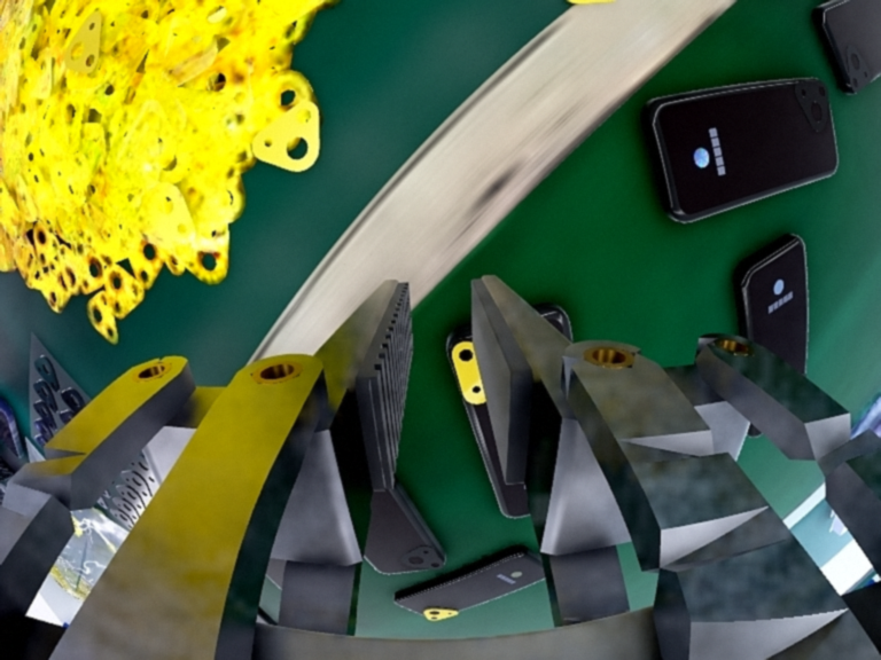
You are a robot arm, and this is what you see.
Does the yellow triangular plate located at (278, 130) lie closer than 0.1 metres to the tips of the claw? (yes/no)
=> Yes
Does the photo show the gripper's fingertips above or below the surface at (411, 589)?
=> In the photo, the gripper's fingertips are above the surface at (411, 589).
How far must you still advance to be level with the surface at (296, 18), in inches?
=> It's 0.7 inches.
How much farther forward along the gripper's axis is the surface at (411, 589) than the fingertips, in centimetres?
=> The surface at (411, 589): 5.0 centimetres.
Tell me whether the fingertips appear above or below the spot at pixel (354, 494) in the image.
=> The fingertips appear above the spot at pixel (354, 494) in the image.
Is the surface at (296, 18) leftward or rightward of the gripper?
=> I'd say left.
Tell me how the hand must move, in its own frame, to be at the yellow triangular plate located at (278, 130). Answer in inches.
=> Go 2.2 inches to the left, 2.4 inches up and 0.9 inches forward.
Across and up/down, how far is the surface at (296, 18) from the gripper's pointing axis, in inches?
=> In the gripper's own frame, pointing the fingers straight at the surface at (296, 18) calls for a shift of 1.9 inches to the left and 4.0 inches up.
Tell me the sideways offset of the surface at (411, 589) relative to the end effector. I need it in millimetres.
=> Probably 20 millimetres to the left.
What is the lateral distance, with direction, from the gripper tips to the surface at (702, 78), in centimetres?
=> It's 10.0 centimetres to the right.
